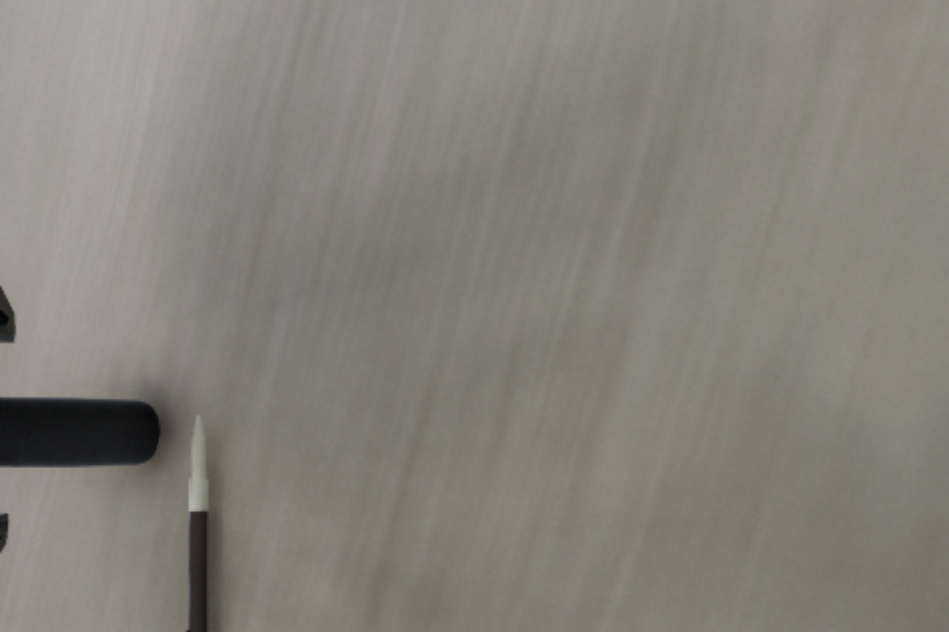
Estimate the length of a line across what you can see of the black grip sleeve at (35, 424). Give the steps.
Real size ≈ 1.1 cm
Edges: (35, 397), (35, 466)
Size in pixels = 466 − 397 = 69 px
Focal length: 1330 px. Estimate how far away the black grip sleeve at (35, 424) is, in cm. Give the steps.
Distance = focal length × real size ÷ size in pixels = 1330 × 1.1 ÷ 69 = 21.2 cm
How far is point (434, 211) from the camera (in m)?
0.19
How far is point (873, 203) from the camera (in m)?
0.14
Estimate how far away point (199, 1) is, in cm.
22.6
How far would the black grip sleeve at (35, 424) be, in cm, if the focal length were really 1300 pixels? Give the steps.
Distance = focal length × real size ÷ size in pixels = 1300 × 1.1 ÷ 69 = 20.7 cm
